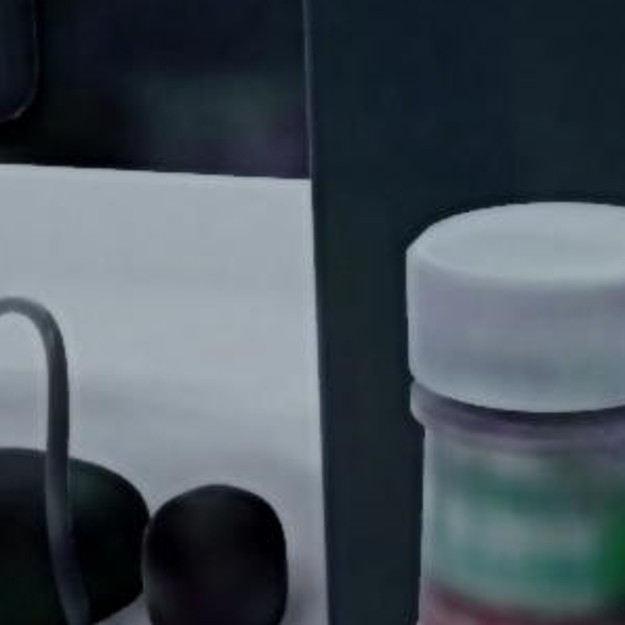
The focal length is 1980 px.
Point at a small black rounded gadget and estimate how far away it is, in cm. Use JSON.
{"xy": [240, 543], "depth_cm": 56.5}
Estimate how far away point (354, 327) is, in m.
0.42
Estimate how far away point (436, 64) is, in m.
0.40
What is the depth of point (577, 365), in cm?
25.7
